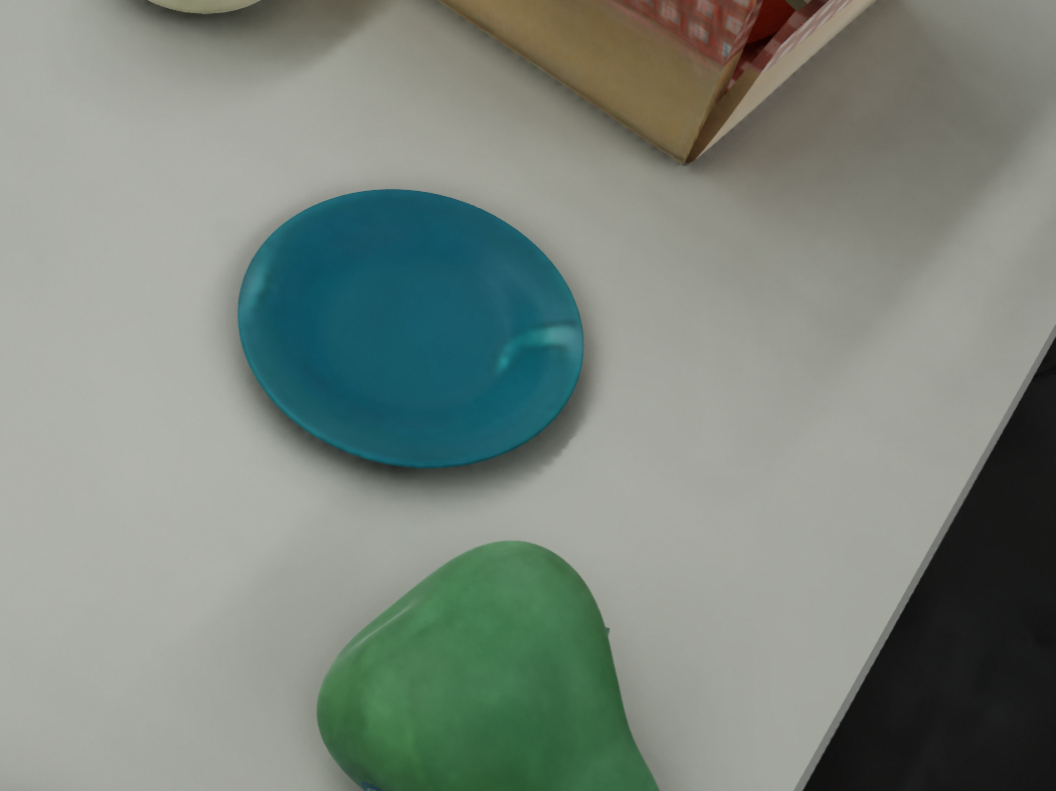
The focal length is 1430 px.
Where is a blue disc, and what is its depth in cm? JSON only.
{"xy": [396, 344], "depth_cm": 40.5}
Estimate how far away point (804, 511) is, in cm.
39.6
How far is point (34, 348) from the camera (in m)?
0.394
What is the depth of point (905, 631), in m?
1.267
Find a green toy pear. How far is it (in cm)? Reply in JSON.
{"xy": [486, 672], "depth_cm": 28.9}
